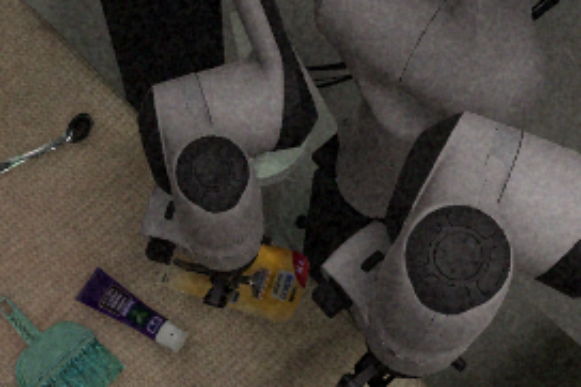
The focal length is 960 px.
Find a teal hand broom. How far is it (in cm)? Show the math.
Position in the image: (60, 366)
Edges: (15, 377), (75, 323)
Span in the image = sqrt((75 - 15)^2 + (377 - 323)^2) = 81 px
Actual span: about 10.3 cm
Distance from the camera = focal length * actual span / span in the image = 960 * 10.3 / 81 = 122.1 cm
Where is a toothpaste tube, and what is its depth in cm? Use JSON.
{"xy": [150, 321], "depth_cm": 123.4}
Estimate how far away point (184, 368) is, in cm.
125.8
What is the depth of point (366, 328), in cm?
76.3
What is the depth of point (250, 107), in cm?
94.5
